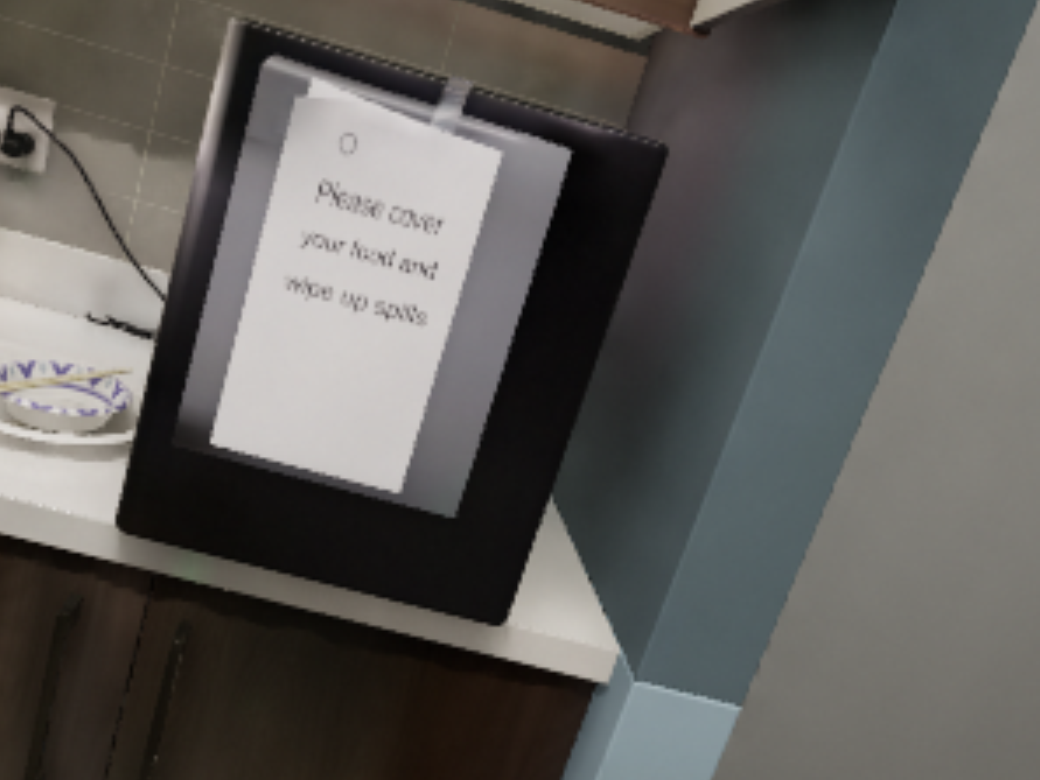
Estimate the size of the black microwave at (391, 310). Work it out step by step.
Real span ≈ 43.7 cm
Opposite edges: (324, 583), (449, 81)
Apparent span = √((449 − 324)² + (583 − 81)²) = 517 px
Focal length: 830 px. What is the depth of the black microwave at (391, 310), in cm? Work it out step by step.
Distance from the camera = focal length × real span / apparent span = 830 × 43.7 / 517 = 70.2 cm
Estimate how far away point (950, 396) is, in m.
1.378
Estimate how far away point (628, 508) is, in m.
0.851
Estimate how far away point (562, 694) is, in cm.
80.3
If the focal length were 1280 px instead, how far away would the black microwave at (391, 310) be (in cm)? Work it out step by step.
Distance from the camera = focal length × real span / apparent span = 1280 × 43.7 / 517 = 108.2 cm
